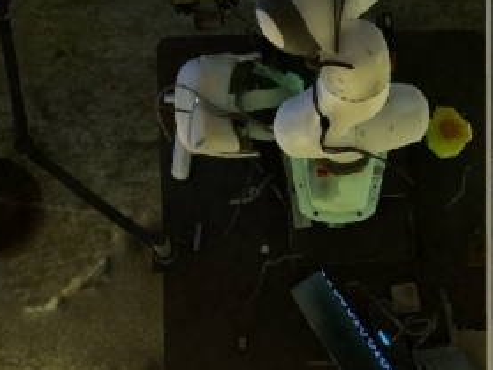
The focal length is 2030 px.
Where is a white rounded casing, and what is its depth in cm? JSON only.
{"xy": [197, 75], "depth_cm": 350.4}
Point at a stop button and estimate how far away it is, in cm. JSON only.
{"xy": [444, 126], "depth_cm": 369.0}
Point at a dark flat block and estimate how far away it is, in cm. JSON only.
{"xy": [398, 365], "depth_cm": 368.0}
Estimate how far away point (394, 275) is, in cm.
374.6
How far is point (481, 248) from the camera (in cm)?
368.9
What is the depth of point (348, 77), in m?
3.106
